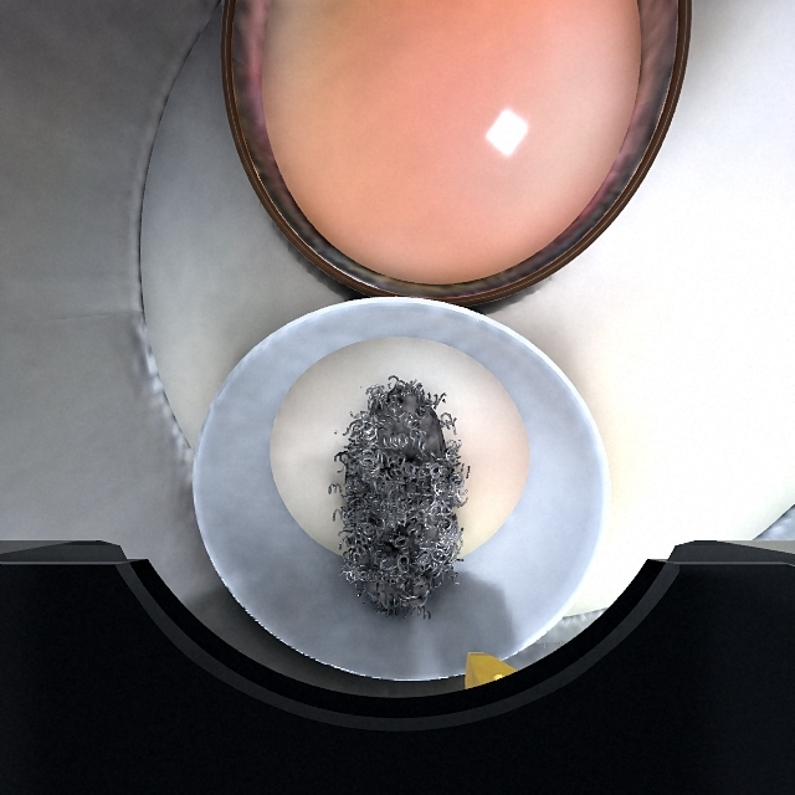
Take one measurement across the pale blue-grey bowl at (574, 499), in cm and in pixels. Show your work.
Physical span ≈ 14.1 cm
Edges: (192, 488), (610, 488)
Span in pixels = 610 - 192 = 418 px
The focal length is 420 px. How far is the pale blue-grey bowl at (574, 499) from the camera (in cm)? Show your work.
Depth = focal length * physical span / span in pixels = 420 * 14.1 / 418 = 14.2 cm
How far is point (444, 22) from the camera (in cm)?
12.0
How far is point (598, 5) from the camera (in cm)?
11.5
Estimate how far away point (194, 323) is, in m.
0.16
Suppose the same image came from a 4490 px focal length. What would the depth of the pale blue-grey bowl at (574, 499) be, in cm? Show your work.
Depth = focal length * physical span / span in pixels = 4490 * 14.1 / 418 = 151.5 cm
